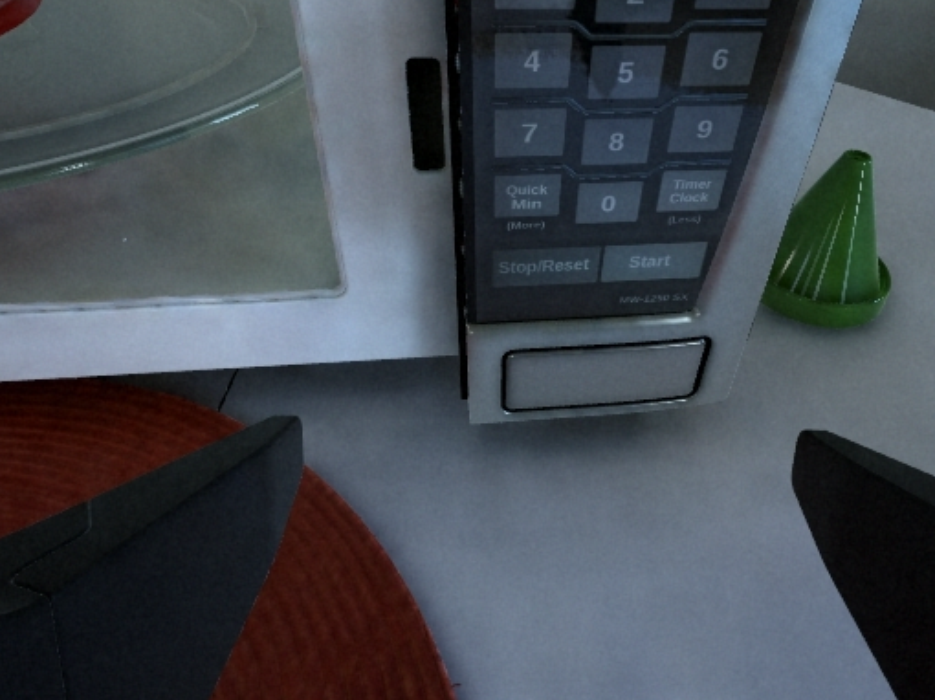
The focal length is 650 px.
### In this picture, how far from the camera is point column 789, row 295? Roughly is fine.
Around 29cm.

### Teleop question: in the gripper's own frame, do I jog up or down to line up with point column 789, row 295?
In gripper coordinates, pointing straight at point column 789, row 295 requires the gripper to move down.

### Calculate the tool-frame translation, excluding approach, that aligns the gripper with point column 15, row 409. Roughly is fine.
The in-plane displacement from the gripper axis to point column 15, row 409 amounts to 19cm left and 5cm down.

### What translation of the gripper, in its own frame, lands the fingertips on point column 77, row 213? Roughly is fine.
17cm left, 1cm up and 15cm forward to reach point column 77, row 213.

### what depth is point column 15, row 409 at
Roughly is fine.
Roughly 24cm from the viewpoint.

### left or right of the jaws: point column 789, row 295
Point column 789, row 295? right.

